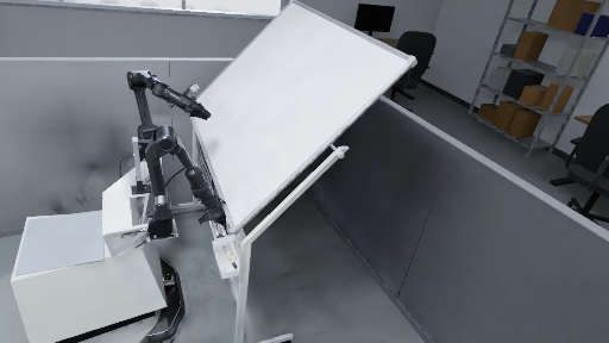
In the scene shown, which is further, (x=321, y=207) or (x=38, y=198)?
(x=321, y=207)

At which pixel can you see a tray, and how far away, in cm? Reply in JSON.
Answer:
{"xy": [228, 270], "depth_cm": 157.4}

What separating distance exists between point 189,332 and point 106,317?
1.368ft

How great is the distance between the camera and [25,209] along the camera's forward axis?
2.294m

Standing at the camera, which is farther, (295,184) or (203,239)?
(295,184)

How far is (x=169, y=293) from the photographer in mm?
2015

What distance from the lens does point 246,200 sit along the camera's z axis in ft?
4.763

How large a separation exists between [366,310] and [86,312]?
145.0 cm

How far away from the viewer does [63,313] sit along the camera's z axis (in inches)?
62.96

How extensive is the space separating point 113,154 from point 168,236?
1182 millimetres

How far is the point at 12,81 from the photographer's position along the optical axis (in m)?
1.936

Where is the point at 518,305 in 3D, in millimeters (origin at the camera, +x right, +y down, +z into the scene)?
(876, 549, 1541)

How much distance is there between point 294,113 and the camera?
1.570 metres

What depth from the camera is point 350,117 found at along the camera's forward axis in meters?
1.346

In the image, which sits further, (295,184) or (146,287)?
(295,184)

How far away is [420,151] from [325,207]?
44.47 inches

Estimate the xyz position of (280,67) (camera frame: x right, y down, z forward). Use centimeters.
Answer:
(-12.1, -51.5, 186.0)

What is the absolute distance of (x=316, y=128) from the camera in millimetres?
1428
